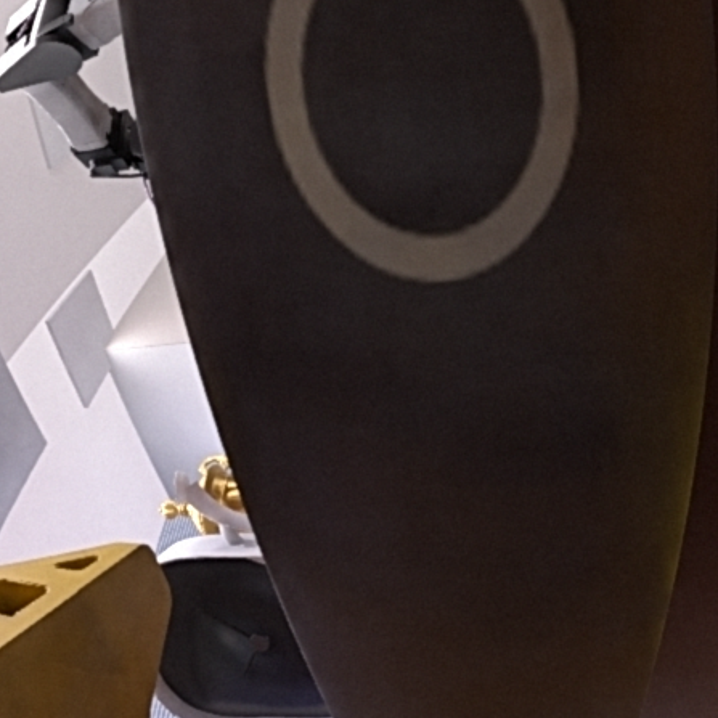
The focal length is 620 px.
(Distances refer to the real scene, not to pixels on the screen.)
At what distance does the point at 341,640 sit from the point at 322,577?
10mm

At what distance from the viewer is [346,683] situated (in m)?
0.07

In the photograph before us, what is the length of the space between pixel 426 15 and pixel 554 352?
0.03 meters

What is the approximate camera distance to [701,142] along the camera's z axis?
3.5 cm

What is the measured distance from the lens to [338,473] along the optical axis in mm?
50

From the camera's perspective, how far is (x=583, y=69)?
0.111 feet

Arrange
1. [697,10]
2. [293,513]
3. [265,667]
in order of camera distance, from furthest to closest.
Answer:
[265,667] → [293,513] → [697,10]

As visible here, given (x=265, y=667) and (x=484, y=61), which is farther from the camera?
(x=265, y=667)

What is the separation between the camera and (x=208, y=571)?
1.390ft

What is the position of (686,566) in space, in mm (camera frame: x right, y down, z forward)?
(93, 63, 158)

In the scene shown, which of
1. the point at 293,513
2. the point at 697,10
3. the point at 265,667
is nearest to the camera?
the point at 697,10

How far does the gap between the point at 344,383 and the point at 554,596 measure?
0.101 feet

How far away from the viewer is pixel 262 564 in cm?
41.9

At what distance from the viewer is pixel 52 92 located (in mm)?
621

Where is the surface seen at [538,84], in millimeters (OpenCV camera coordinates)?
(11, -17, 35)

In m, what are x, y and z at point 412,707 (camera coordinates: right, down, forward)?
(0.005, 0.042, 0.067)

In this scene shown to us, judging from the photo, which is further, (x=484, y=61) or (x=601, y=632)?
(x=601, y=632)

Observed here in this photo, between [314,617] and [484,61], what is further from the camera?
[314,617]

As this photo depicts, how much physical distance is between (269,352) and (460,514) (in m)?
0.02

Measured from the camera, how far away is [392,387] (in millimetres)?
46

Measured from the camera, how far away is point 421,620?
0.06 meters

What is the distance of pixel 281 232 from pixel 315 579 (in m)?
0.03

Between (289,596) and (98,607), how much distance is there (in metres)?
0.04
